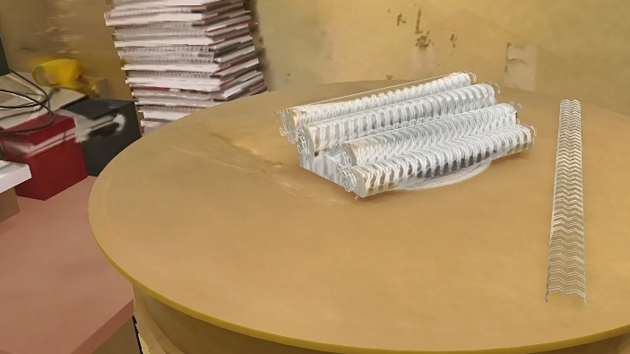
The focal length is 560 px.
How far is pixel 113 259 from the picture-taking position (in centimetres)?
35.1

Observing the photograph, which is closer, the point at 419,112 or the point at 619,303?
the point at 619,303

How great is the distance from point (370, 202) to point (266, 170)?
0.105m

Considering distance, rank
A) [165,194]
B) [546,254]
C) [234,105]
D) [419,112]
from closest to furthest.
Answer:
[546,254], [165,194], [419,112], [234,105]

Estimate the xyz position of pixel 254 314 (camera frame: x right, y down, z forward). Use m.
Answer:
(-0.032, 0.071, 0.295)

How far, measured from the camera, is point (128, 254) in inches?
14.01

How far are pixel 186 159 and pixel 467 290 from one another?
290mm

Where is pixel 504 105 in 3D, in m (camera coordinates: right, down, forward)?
(0.170, -0.064, 0.490)

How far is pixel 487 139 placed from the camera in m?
0.450

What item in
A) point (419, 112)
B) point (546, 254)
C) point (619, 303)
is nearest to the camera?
point (619, 303)

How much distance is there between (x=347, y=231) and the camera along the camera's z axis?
1.217 feet

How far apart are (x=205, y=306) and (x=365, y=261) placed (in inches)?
3.80

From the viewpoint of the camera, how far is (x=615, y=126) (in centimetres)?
53.1

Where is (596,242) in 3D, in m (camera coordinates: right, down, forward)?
(0.175, 0.041, 0.344)

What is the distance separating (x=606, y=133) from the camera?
51.6 centimetres

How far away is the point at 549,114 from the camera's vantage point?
573 mm

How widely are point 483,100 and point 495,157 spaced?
0.237 feet

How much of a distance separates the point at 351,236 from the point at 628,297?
0.161 meters

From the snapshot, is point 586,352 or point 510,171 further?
point 510,171

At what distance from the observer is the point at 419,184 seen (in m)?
0.430

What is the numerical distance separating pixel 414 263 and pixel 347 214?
0.074 m

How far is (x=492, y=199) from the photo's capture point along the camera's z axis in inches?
15.88

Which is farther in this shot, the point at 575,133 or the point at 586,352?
the point at 575,133
